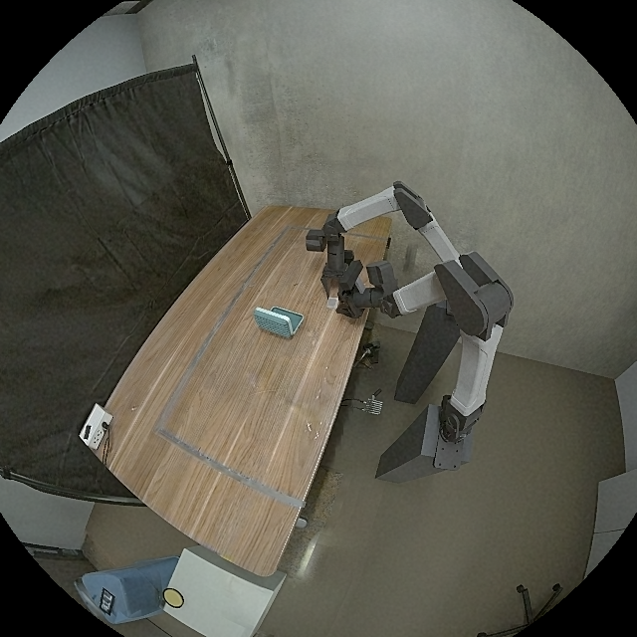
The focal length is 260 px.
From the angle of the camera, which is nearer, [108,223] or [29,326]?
[29,326]

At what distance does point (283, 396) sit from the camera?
2.167ft

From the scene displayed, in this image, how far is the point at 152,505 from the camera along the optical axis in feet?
1.491

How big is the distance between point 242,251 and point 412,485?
1504mm

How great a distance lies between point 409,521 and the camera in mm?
1017

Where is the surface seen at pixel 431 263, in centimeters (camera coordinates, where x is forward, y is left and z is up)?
(132.4, -63.4, 31.0)

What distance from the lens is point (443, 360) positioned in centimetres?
103.8

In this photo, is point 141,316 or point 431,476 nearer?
point 141,316

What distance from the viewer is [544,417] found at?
122.9 cm

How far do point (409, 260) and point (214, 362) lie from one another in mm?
1143

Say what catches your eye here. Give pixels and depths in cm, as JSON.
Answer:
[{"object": "teal case", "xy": [275, 320], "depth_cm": 70.9}, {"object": "white power strip", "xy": [97, 427], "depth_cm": 54.5}]

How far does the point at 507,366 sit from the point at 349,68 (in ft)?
6.790

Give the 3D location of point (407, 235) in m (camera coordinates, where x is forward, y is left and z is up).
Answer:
(1.254, -0.471, 0.439)

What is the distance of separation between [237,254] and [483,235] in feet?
3.969

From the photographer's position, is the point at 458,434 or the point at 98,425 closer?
the point at 458,434

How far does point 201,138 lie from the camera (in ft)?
2.829

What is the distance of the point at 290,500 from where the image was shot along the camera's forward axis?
48.6 cm

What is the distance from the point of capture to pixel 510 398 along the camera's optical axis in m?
1.378
